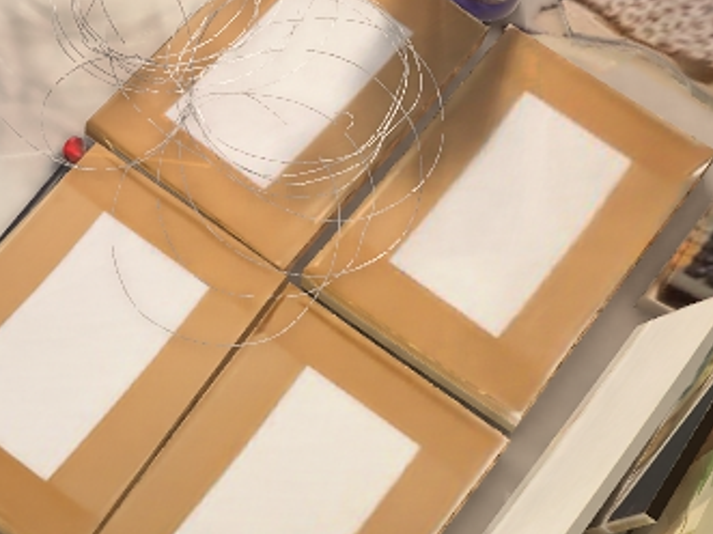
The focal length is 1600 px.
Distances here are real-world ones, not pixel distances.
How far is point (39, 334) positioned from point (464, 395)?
1.276 ft

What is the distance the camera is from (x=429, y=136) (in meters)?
1.546

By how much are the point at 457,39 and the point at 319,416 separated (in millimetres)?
419

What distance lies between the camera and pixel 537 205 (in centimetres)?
152.7

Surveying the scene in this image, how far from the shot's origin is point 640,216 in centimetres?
153.0

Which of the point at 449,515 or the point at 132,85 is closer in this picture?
the point at 449,515

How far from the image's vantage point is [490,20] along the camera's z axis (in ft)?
5.400

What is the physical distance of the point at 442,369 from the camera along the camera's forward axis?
145.2cm

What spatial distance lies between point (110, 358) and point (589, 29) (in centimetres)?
60.7

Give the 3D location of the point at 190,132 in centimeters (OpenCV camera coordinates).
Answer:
(-15.8, -12.8, 152.1)

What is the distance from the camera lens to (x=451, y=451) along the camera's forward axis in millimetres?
1414

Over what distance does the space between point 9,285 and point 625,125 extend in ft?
2.000

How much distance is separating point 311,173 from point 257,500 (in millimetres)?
325

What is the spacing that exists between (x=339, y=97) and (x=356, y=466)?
14.65 inches

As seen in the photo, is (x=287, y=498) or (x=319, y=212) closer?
(x=287, y=498)

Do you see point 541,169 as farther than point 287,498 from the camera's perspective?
Yes

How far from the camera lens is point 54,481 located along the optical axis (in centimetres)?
136.7

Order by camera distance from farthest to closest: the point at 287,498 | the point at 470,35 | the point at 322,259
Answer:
the point at 470,35, the point at 322,259, the point at 287,498

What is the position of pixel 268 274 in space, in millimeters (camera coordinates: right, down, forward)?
(-81, 7, 1467)

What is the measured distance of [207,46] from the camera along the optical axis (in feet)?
5.128

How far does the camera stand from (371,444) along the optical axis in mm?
1410

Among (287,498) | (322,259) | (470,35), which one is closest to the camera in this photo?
(287,498)

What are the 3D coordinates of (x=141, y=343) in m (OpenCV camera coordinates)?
(-0.193, 0.069, 1.429)
